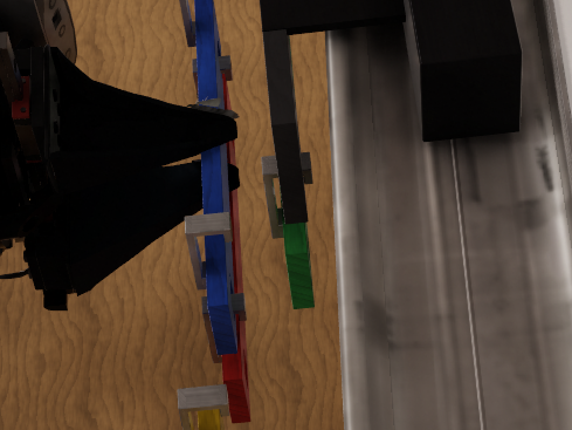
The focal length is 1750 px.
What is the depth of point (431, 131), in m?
0.565
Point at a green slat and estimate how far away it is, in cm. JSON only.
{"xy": [293, 258], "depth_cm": 61.8}
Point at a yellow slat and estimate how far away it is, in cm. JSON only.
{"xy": [211, 413], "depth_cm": 63.0}
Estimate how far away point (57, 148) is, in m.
0.698
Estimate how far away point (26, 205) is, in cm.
71.5
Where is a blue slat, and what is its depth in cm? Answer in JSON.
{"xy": [212, 176], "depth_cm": 70.0}
